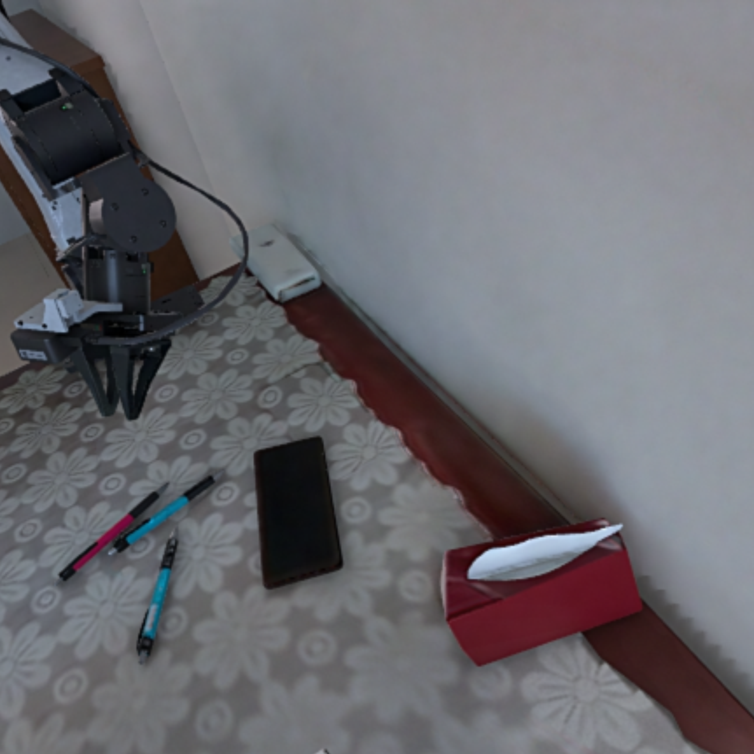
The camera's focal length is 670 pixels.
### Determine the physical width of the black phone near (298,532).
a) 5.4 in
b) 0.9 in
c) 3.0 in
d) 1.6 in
c) 3.0 in

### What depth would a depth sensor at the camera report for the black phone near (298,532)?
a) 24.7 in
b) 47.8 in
a) 24.7 in

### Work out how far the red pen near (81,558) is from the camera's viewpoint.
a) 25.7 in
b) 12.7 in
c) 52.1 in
a) 25.7 in

